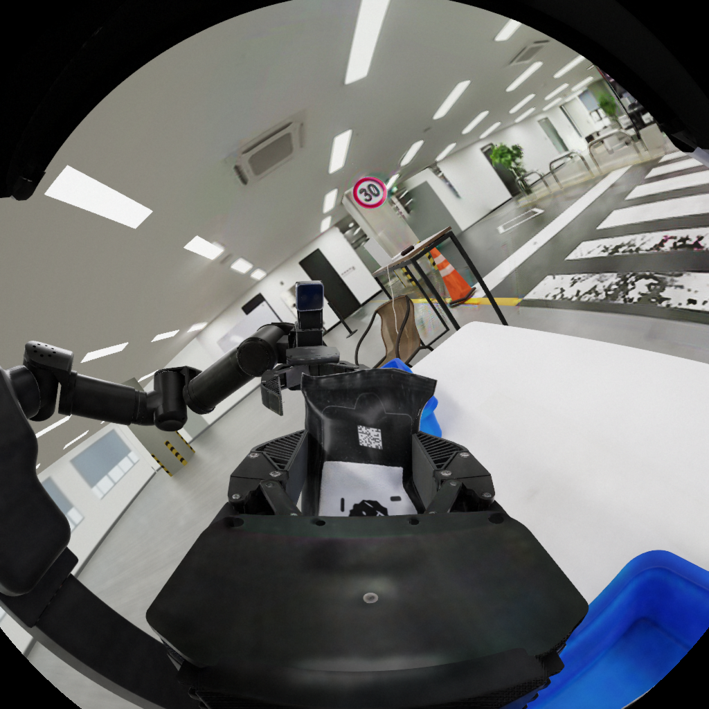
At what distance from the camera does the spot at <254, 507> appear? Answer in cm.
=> 10.7 cm
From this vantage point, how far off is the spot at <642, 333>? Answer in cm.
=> 112.0 cm
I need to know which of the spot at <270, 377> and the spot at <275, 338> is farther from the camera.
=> the spot at <275, 338>
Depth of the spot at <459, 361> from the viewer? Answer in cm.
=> 69.2 cm
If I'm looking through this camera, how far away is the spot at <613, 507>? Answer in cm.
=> 19.5 cm
